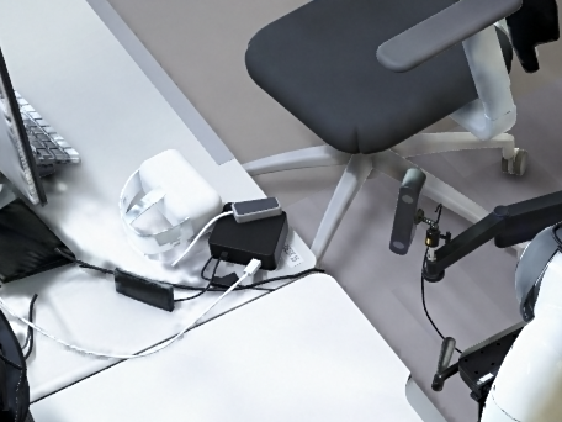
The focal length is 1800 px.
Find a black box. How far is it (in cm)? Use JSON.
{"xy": [245, 241], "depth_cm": 310.2}
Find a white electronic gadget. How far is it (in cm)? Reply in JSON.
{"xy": [175, 199], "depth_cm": 314.4}
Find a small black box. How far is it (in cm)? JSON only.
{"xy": [157, 293], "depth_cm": 305.6}
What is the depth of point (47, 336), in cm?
304.9
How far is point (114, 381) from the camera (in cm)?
298.5
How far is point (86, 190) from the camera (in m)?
3.314
